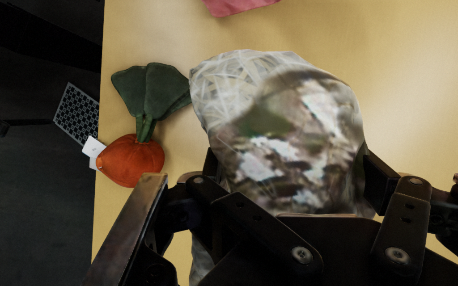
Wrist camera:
Query: The gripper must shift which way to line up with the plush vegetable toy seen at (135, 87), left or right? Reply in plain English.
Result: Left.
Query: What's the camera depth reading for the plush vegetable toy, in centimeters? Reply in plain English.
Result: Approximately 38.6 cm.
